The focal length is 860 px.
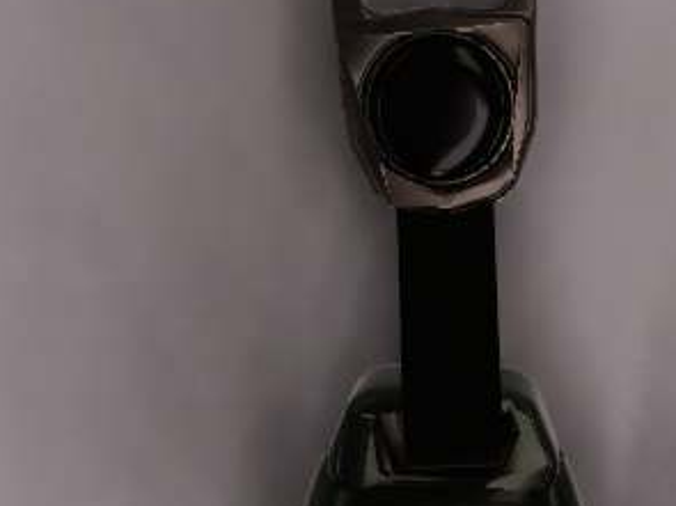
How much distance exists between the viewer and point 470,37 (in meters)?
0.08

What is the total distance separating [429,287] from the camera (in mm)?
89

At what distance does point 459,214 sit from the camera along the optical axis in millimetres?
88

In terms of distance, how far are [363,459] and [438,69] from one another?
1.61 inches

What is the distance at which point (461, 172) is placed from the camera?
0.283 ft

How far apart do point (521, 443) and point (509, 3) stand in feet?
0.15

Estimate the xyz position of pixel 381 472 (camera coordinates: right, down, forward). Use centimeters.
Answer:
(0.5, 2.3, 9.1)

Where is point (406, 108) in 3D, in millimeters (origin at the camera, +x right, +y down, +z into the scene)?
(7, -14, 86)

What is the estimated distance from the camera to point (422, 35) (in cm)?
8.5

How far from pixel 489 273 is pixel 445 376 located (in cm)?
1.2

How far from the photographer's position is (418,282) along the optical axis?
0.09 meters

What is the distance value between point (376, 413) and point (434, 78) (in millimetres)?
34

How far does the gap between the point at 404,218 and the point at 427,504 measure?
0.100 ft

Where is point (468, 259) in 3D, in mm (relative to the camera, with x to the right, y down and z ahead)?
(14, 1, 88)

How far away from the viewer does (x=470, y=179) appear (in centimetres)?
8.7

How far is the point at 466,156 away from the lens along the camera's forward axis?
0.281 ft

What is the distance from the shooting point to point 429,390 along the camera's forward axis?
0.284ft
